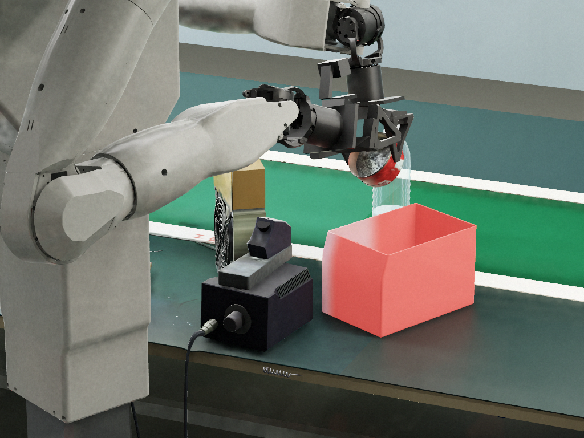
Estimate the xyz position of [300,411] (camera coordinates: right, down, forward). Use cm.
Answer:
(1.8, 42.8, 481.3)

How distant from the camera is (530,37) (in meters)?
3.66

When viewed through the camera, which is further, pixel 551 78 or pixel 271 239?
pixel 551 78

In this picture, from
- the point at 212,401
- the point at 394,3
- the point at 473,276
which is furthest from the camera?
the point at 212,401

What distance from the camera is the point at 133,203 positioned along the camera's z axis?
110.72 inches

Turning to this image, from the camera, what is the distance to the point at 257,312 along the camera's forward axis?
3.29m

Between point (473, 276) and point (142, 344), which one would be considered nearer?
point (142, 344)

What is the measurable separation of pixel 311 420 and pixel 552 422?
166.8cm

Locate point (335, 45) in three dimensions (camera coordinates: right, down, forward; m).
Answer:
(0.069, -0.277, 3.448)

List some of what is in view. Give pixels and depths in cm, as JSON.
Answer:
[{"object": "black soldering station", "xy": [265, 327], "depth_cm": 329.5}, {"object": "black cord", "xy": [192, 339], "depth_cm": 329.6}, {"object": "red plastic bin", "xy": [378, 282], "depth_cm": 334.5}, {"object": "black angular holder", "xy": [266, 239], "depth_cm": 335.7}]

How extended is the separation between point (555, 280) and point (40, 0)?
109.6 centimetres

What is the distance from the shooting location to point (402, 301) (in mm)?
3382

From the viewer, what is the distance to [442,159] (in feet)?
13.69

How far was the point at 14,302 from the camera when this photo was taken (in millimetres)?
3226

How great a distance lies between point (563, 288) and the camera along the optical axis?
3560 millimetres

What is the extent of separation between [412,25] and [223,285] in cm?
67.5

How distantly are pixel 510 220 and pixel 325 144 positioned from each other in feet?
2.72

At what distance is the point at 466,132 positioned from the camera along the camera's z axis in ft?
14.19
